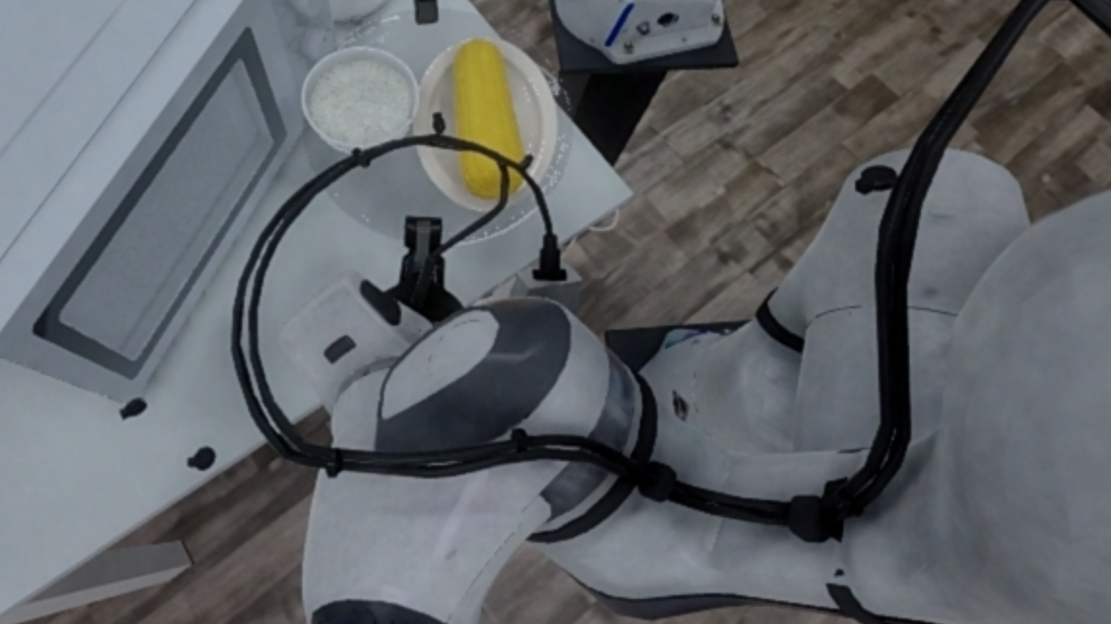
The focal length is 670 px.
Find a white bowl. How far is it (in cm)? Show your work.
Location: (377, 55)
Edge pixels: (304, 114), (416, 80)
Size in pixels = √((416 − 304)² + (114 − 80)²) = 117 px
Physical size ≈ 10.0 cm
Depth = focal length × physical size / size in pixels = 670 × 10.0 / 117 = 57.3 cm
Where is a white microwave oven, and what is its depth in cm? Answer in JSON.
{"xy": [128, 111], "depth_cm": 50.7}
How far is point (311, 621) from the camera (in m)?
0.288
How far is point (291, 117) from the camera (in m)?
0.741
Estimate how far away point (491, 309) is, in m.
0.307
